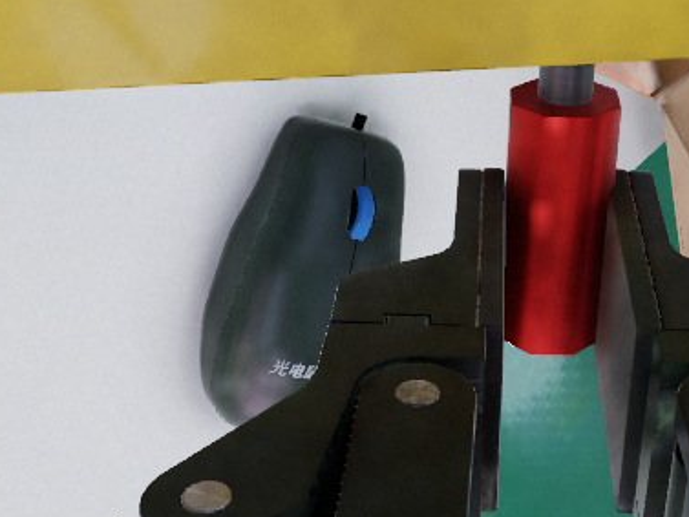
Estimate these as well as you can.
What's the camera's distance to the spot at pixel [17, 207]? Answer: 39.9 cm
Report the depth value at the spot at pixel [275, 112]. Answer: 43.5 cm
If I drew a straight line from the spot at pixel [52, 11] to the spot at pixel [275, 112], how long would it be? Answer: 32.0 cm
